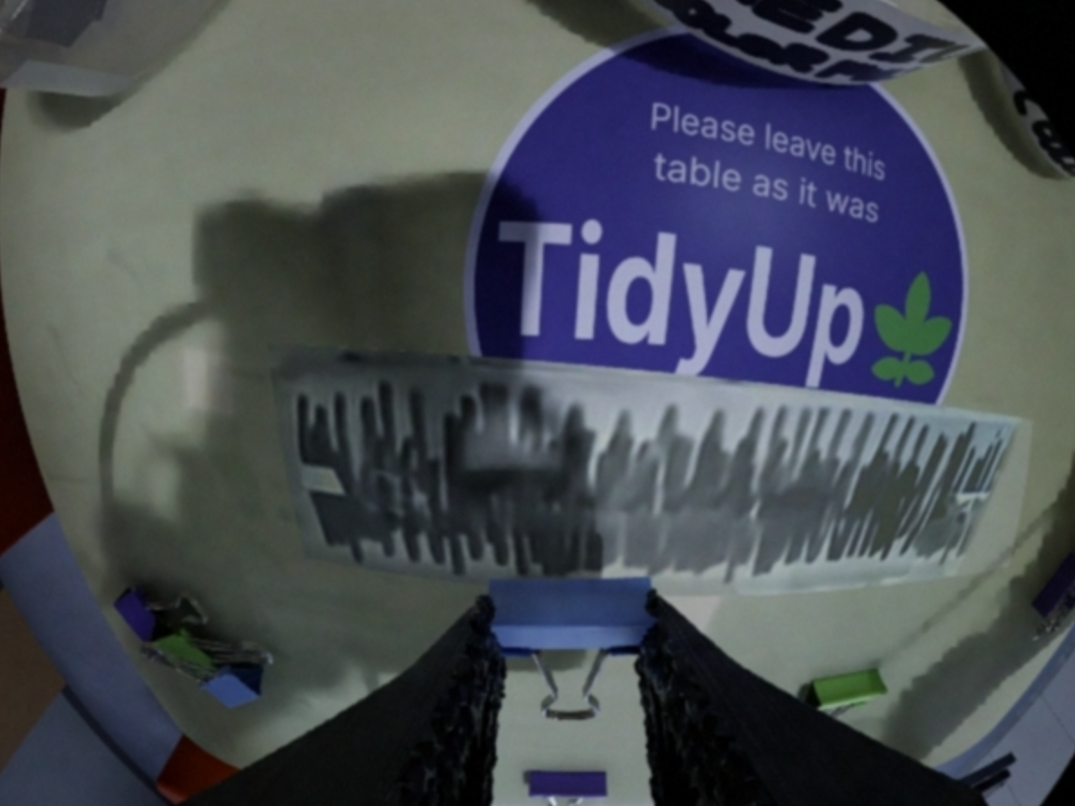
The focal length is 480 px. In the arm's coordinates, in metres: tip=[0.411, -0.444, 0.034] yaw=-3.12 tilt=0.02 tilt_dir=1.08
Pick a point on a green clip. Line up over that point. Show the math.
Green clip: at (184, 644)
Going straight down, the gripper lands at: (569, 549)
Error right in the image: about -0.144 m
Error up in the image: about -0.050 m
Image right, in the arm's axes = (cos(yaw), sin(yaw)) = (cos(-3.12), sin(-3.12)) = (-1.000, -0.022)
Image up, in the arm's axes = (-sin(yaw), cos(yaw)) = (0.022, -1.000)
Move = error right * image right + error up * image up = -0.144 * (-1.000, -0.022) + (-0.050) * (0.022, -1.000) = (0.143, 0.053) m
Goal = tip + move = (0.411, -0.444) + (0.143, 0.053) = (0.554, -0.391) m
Length of the move = sqrt(0.143^2 + 0.053^2) = 0.153 m
Lined up to begin with (within 0.02 m)? 0.153 >= 0.02, so no
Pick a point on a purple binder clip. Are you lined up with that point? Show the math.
Purple binder clip: at (1052, 594)
Going straight down, the gripper lands at: (569, 549)
Error right in the image: about 0.229 m
Error up in the image: about -0.056 m
Image right, in the arm's axes = (cos(yaw), sin(yaw)) = (cos(-3.12), sin(-3.12)) = (-1.000, -0.022)
Image up, in the arm's axes = (-sin(yaw), cos(yaw)) = (0.022, -1.000)
Move = error right * image right + error up * image up = 0.229 * (-1.000, -0.022) + (-0.056) * (0.022, -1.000) = (-0.230, 0.051) m
Goal = tip + move = (0.411, -0.444) + (-0.230, 0.051) = (0.181, -0.393) m
Length of the move = sqrt((-0.230)^2 + 0.051^2) = 0.236 m
Lined up (within 0.02 m)? 0.236 >= 0.02, so no
